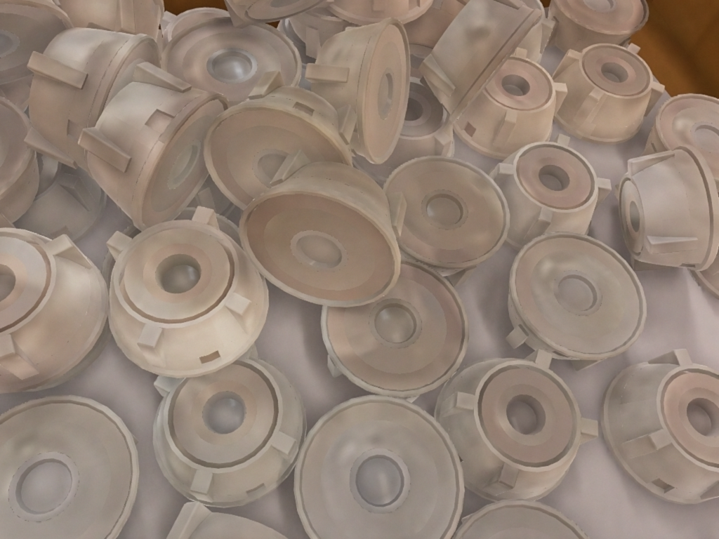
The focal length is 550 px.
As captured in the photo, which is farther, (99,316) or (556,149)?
(556,149)

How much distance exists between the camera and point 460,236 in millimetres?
156

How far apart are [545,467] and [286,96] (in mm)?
105

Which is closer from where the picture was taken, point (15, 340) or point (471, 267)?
point (15, 340)

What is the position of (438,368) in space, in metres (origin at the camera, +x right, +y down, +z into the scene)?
(0.020, 0.025, 0.137)

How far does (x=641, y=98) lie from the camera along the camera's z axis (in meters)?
0.189

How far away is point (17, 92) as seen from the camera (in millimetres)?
155

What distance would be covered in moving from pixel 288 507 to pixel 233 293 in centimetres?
5.6

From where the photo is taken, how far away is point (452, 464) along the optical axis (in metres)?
0.127

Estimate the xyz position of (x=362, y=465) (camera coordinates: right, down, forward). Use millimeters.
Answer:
(1, 45, 126)

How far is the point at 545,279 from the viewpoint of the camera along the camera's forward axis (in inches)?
5.99

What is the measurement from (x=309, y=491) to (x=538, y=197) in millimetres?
106

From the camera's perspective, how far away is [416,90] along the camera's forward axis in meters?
0.179

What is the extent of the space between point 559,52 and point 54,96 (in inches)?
7.30

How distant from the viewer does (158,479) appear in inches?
5.28

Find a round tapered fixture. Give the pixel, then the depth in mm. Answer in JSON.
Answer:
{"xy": [673, 207], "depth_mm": 154}

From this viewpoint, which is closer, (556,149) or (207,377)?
(207,377)

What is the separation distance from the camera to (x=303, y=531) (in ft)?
0.434
